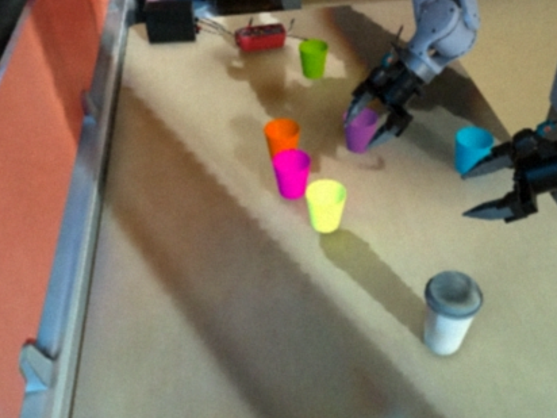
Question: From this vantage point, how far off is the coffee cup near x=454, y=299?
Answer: approx. 846 millimeters

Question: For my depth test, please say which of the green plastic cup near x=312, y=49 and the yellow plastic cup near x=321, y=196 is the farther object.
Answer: the green plastic cup

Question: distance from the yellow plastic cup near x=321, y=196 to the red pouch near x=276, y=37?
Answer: approx. 679 millimeters

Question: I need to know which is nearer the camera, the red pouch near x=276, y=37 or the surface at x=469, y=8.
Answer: the surface at x=469, y=8

